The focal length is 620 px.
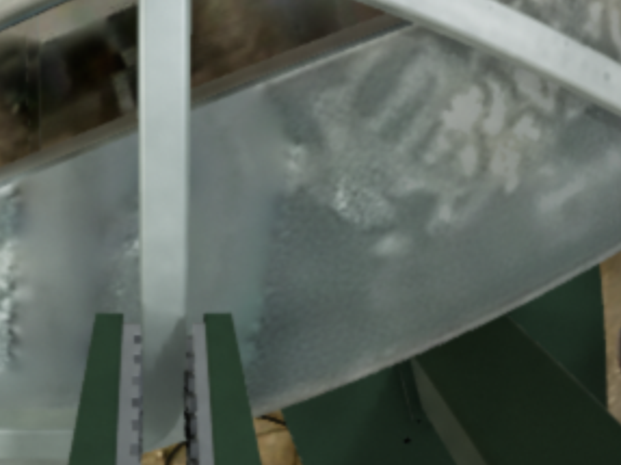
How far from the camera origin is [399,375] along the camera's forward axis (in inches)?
35.28

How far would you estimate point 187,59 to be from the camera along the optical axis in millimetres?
94

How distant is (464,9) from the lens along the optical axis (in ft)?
0.49

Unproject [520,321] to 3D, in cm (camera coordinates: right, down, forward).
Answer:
(32.6, 13.9, 91.6)

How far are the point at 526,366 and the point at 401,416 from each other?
0.867 ft

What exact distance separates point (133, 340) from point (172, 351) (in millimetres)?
14

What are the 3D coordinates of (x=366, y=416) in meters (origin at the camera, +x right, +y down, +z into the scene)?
(0.093, 0.276, 0.909)

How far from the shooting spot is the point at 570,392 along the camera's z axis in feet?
2.14

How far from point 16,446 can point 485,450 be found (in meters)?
0.61

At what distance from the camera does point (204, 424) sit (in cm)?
8.9

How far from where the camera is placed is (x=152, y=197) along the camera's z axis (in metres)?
0.10

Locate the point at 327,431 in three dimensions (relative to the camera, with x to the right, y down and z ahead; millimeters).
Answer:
(35, 298, 904)

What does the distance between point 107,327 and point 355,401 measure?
0.84 meters

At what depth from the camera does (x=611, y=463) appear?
1.777 ft

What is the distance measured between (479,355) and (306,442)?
298mm

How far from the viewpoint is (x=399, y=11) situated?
149 millimetres

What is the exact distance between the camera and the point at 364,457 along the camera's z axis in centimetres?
93.8
